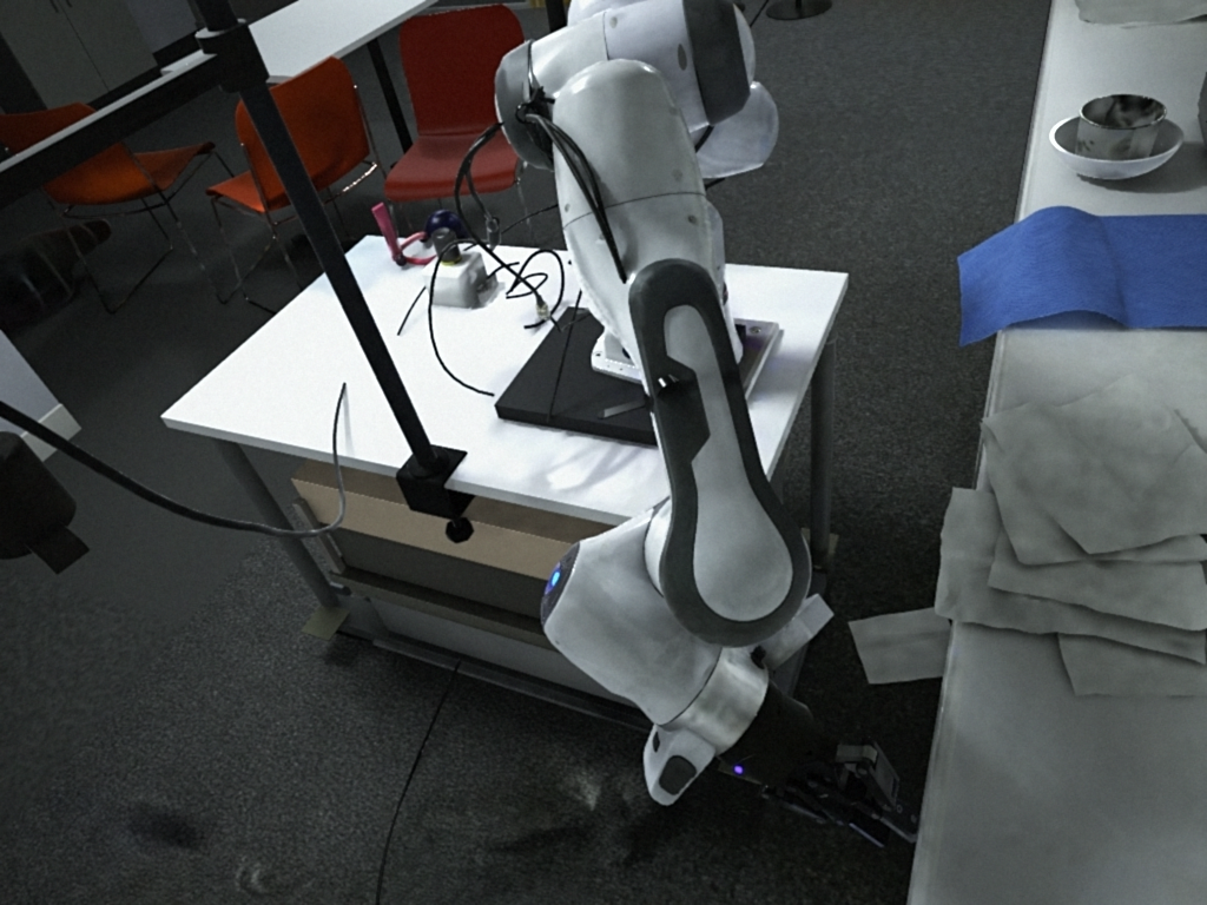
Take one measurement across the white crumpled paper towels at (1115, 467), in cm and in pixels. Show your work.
True span ~ 15.6 cm
Endpoints: (1032, 490), (1198, 445)
Span in the image = sqrt((1198 - 1032)**2 + (490 - 445)**2) = 172 px
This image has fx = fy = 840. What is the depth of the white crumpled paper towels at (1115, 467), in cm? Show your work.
Distance from the camera = focal length * true span / span in the image = 840 * 15.6 / 172 = 76.2 cm
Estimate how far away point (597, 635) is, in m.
0.611
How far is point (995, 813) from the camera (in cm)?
60.2
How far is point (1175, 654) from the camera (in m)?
0.654
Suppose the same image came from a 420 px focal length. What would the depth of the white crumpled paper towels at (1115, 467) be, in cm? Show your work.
Distance from the camera = focal length * true span / span in the image = 420 * 15.6 / 172 = 38.1 cm
